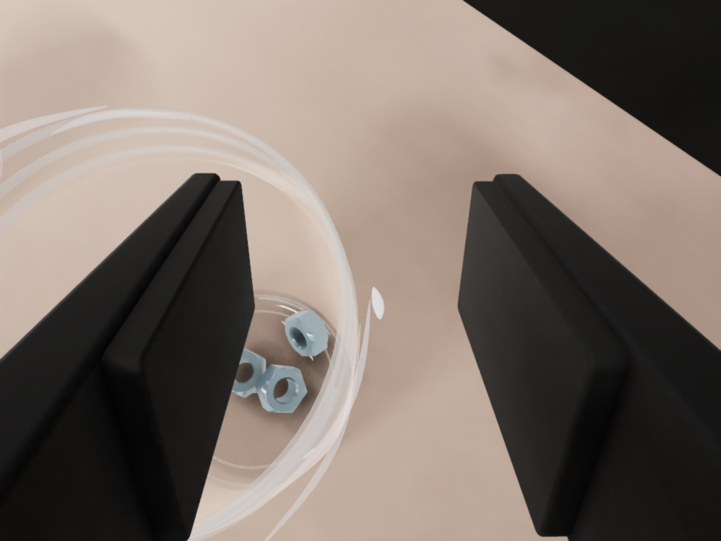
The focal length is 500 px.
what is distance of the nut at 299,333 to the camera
Measured from the camera, the nut at 299,333 is 216mm away.
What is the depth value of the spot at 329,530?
Relative to the camera, the spot at 329,530 sits at a depth of 200mm.
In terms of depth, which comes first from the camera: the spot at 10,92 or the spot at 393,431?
Between the spot at 10,92 and the spot at 393,431, the lens is nearest to the spot at 393,431.
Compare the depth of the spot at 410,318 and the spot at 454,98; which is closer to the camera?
The nearer to the camera, of the spot at 410,318 and the spot at 454,98, is the spot at 410,318.
